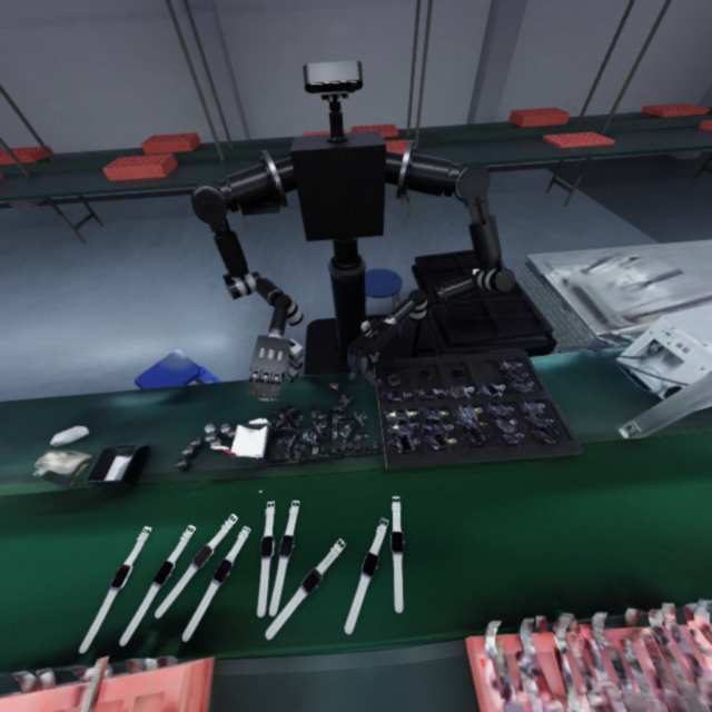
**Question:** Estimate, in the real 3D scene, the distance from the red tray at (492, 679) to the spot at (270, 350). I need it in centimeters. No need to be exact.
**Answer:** 90cm

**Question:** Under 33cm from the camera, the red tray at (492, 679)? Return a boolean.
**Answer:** False

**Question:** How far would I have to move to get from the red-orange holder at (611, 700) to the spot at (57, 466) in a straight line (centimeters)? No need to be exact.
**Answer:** 145cm

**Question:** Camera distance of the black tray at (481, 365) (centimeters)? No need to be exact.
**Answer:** 108cm

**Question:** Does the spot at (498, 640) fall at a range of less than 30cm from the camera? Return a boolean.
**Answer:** False

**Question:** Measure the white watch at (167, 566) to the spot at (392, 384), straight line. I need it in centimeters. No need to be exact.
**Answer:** 82cm

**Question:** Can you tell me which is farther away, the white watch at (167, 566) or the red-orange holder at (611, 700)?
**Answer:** The white watch

